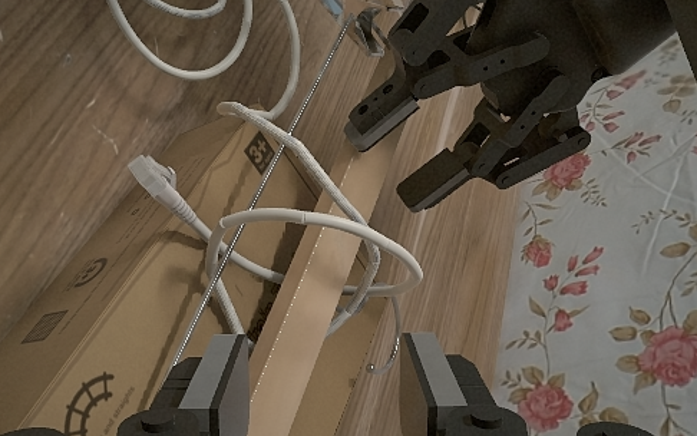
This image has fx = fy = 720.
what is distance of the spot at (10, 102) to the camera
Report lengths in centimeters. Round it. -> That's 33cm.
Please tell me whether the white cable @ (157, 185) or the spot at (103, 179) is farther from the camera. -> The spot at (103, 179), I'd say.
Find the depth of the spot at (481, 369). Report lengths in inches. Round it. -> Roughly 27in from the viewpoint.
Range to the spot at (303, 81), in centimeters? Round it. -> Depth: 53cm.
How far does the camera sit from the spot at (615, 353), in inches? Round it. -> That's 26in.
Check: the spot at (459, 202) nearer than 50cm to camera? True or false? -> false
